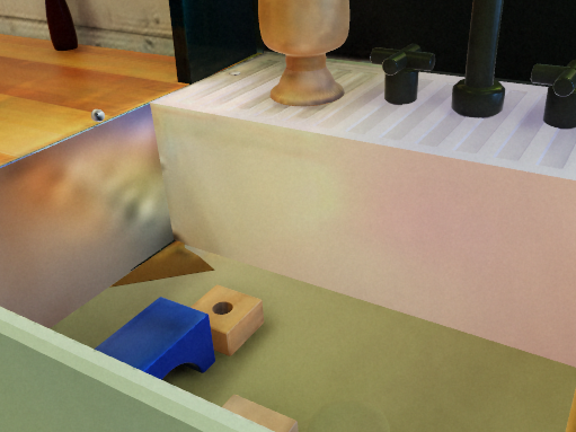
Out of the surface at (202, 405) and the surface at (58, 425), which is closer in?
Comparing the surface at (202, 405) and the surface at (58, 425), the smaller distance from the camera belongs to the surface at (202, 405).
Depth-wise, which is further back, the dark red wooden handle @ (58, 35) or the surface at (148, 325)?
Given the dark red wooden handle @ (58, 35) and the surface at (148, 325), the farther one from the lens is the dark red wooden handle @ (58, 35).
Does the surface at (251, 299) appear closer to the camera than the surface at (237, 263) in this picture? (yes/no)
yes
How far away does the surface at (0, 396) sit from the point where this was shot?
Along the camera's viewing axis, the surface at (0, 396) is 7.9 inches out.
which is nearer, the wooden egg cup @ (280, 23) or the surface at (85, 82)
Of the wooden egg cup @ (280, 23) and the surface at (85, 82), the one in front from the camera's view is the wooden egg cup @ (280, 23).
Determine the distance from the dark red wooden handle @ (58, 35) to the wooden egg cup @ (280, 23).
Taking depth into account, the dark red wooden handle @ (58, 35) and the wooden egg cup @ (280, 23) are 8.9 inches apart.
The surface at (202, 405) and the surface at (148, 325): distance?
The vector from the surface at (202, 405) to the surface at (148, 325) has a length of 5.2 inches.
